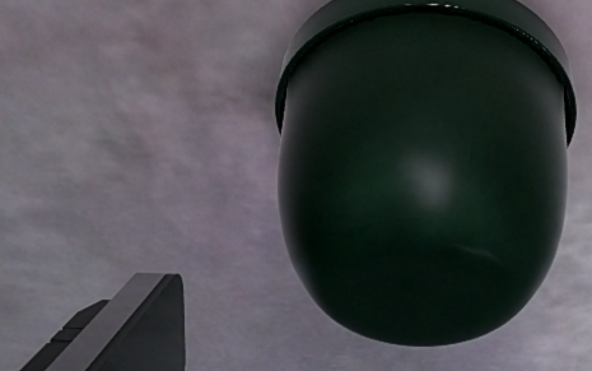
**Question:** Is the surface at <350, 245> out past 4 inches from the camera? Reply YES or NO.
**Answer:** YES

**Question:** Is the surface at <316, 79> out past 5.5 inches from the camera? Reply YES or NO.
**Answer:** YES

**Question:** Is the surface at <69, 315> out past 8 inches from the camera? Reply YES or NO.
**Answer:** YES

